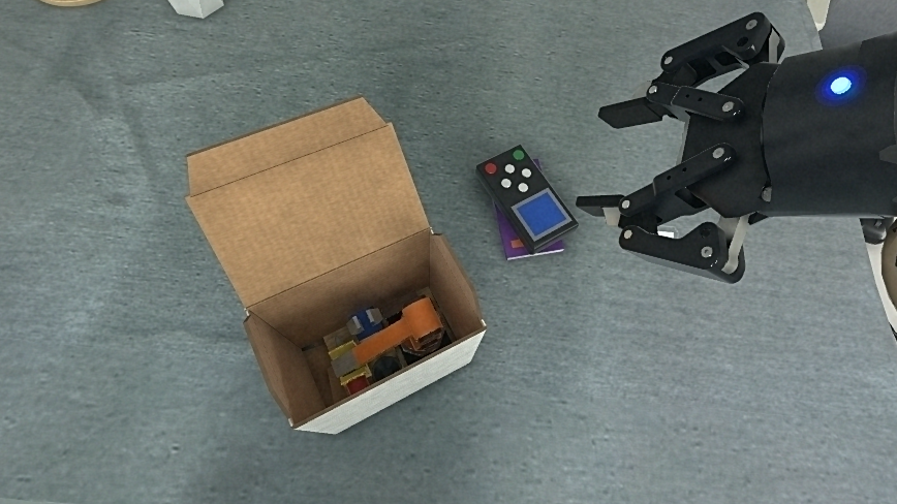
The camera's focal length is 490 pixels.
Question: In terms of depth, which comes first from the camera: the box or the controller?
(A) the controller
(B) the box
Answer: (B) the box

Question: What's the real length of the controller, longest dimension?
(A) 5 inches
(B) 2 inches
Answer: (A) 5 inches

Question: I need the actual distance from the controller at [534, 202] to the box at [284, 217], not the on-screen one.
(A) 6 inches
(B) 11 inches
Answer: (B) 11 inches

Question: Does the controller fit in 3 inches of space side to side?
(A) Yes
(B) No
Answer: (A) Yes

